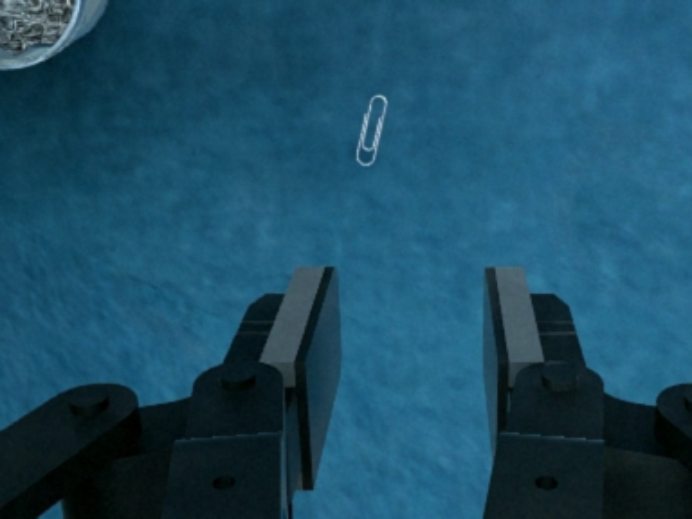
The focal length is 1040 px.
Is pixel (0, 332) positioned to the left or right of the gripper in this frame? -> Left.
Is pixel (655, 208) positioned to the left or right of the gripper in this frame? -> Right.
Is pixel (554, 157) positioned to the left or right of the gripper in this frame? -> Right.
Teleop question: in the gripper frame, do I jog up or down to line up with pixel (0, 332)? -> Down.
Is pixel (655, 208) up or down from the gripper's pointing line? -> Down.
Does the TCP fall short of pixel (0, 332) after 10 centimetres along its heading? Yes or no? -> Yes.
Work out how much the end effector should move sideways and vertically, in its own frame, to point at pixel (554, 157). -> Right 4.8 centimetres, then down 4.3 centimetres.
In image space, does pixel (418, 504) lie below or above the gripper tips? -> Below.
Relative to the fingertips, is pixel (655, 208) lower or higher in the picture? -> Higher.
